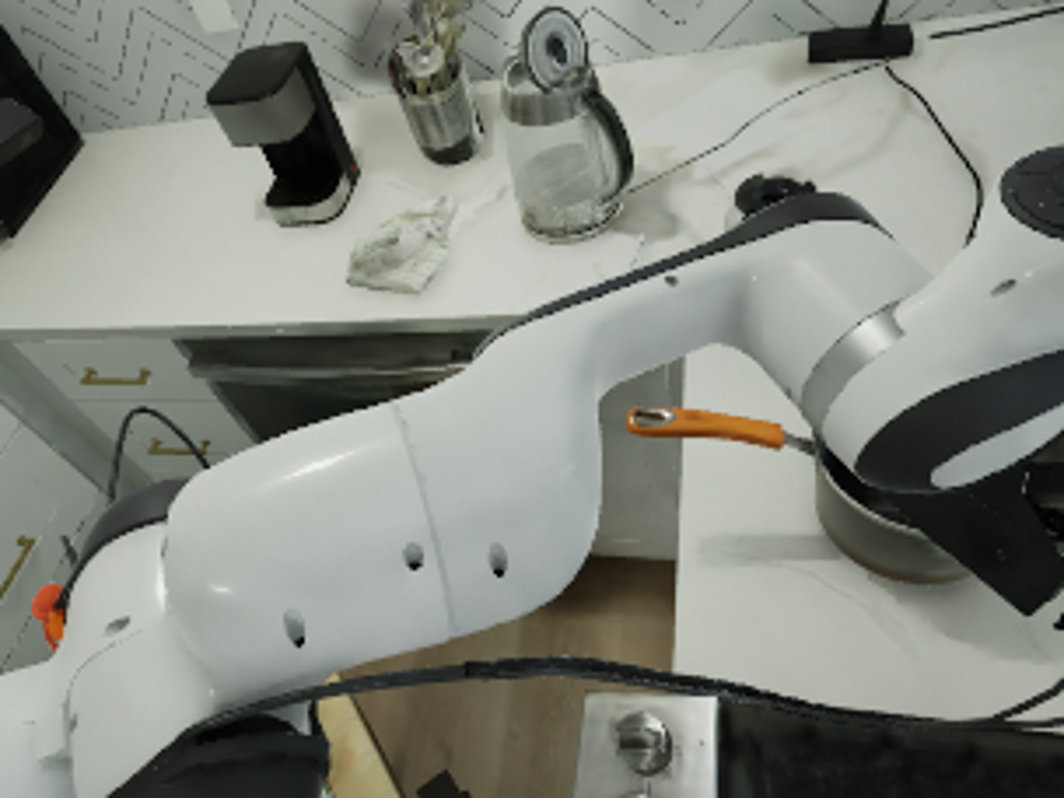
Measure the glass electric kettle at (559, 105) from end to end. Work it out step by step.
Actual size ≈ 29.7 cm
Endpoints: (541, 11), (584, 227)
Size in the image = sqrt((584 - 541)^2 + (227 - 11)^2) = 220 px
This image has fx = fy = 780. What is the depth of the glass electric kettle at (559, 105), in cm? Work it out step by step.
Distance from the camera = focal length * actual size / size in the image = 780 * 29.7 / 220 = 105.3 cm
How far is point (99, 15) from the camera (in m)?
1.598
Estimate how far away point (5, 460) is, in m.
1.604
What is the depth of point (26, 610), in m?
1.657
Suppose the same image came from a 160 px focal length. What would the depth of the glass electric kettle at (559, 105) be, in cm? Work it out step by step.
Distance from the camera = focal length * actual size / size in the image = 160 * 29.7 / 220 = 21.6 cm
